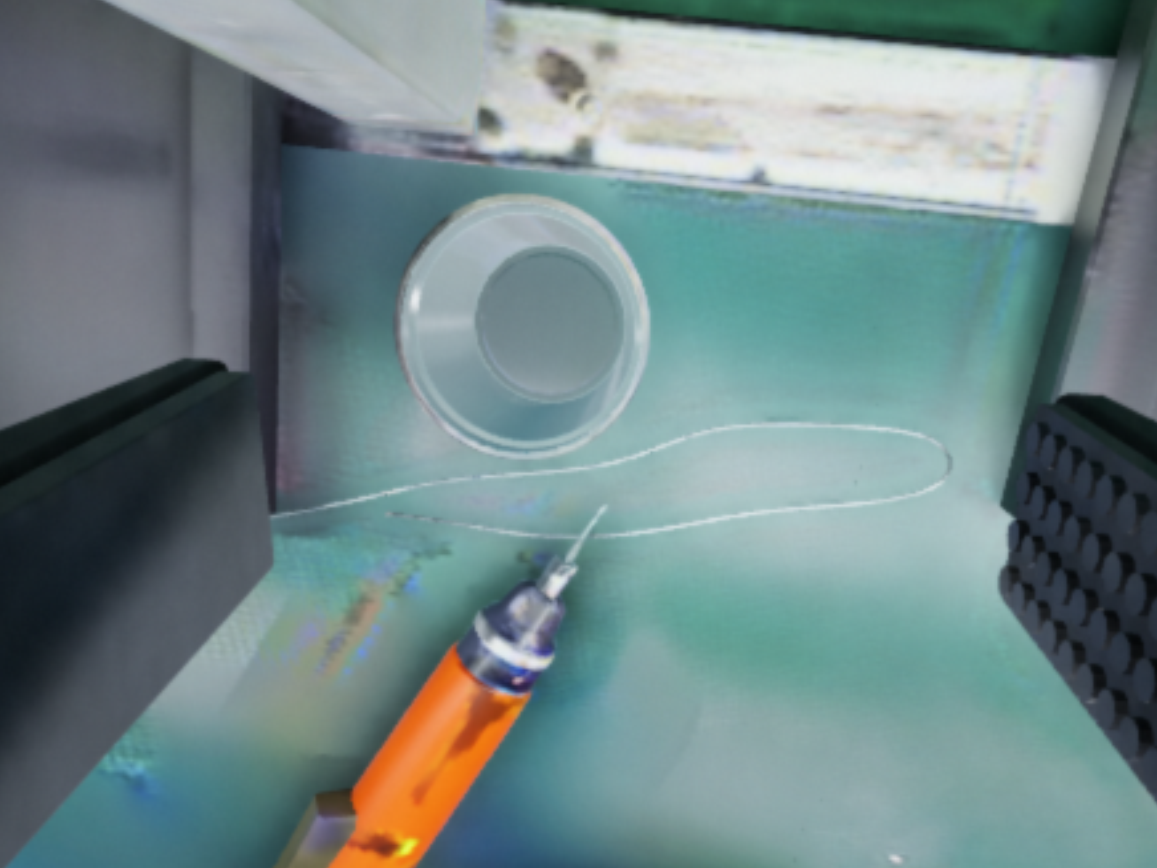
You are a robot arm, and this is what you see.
- For a 100 mm opening, is the empty clear cup narrow enough?
- yep
